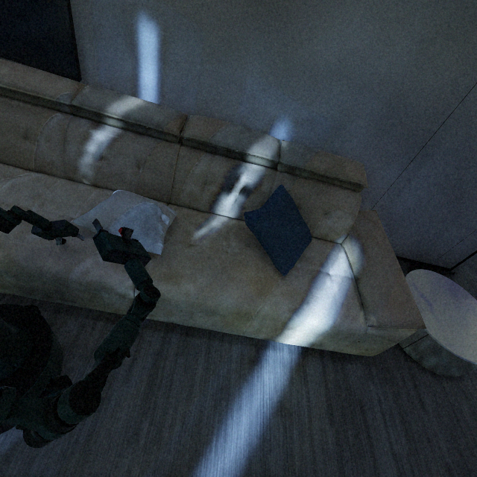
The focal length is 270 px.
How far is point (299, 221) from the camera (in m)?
1.58
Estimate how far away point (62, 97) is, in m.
1.47
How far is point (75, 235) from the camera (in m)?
1.19
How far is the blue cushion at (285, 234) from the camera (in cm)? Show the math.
Real size ≈ 36.6 cm
Opposite edges: (264, 204), (300, 256)
Apparent size = √((300 − 264)² + (256 − 204)²) = 63 px
Distance = focal length × real size / apparent size = 270 × 36.6 / 63 = 156.9 cm
